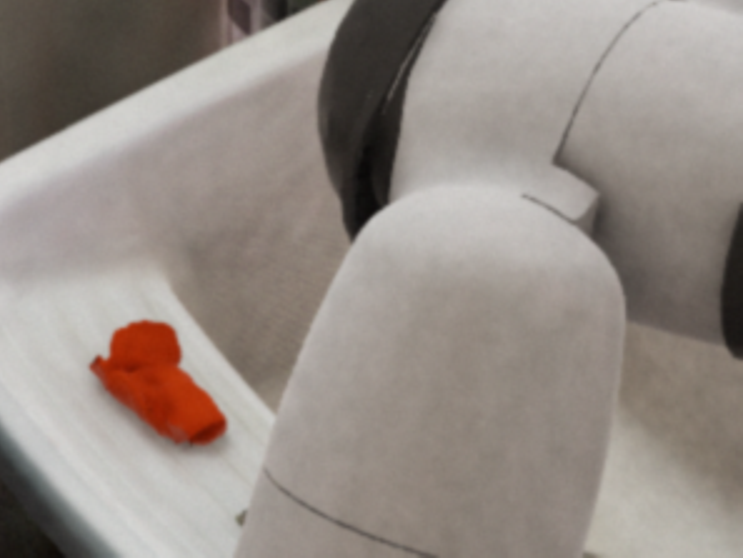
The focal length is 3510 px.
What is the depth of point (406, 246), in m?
1.128
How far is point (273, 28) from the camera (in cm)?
208.7
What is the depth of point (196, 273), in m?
2.119
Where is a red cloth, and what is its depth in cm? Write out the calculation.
Location: (171, 409)
Edges: (117, 329), (204, 445)
Size in pixels = sqrt((204 - 117)^2 + (445 - 329)^2) = 145 px
True size: about 8.3 cm
Depth = focal length * true size / size in pixels = 3510 * 8.3 / 145 = 200.9 cm
